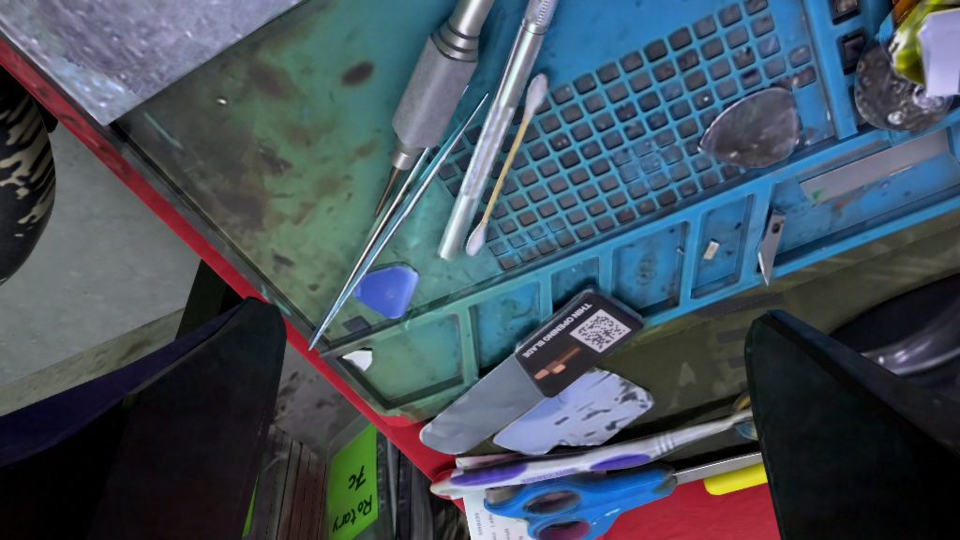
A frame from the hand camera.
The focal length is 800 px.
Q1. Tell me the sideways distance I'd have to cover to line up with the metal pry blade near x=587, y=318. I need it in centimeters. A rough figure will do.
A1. 3 right

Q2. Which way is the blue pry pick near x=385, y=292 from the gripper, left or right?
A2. left

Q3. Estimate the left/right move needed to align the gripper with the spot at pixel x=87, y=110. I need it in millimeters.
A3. 130 left

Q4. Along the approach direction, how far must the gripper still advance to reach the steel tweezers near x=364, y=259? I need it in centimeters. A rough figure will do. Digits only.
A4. 9

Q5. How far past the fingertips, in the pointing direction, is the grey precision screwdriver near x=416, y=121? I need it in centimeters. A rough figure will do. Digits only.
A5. 10

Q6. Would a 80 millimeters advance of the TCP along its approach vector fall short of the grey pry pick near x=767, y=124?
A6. Yes

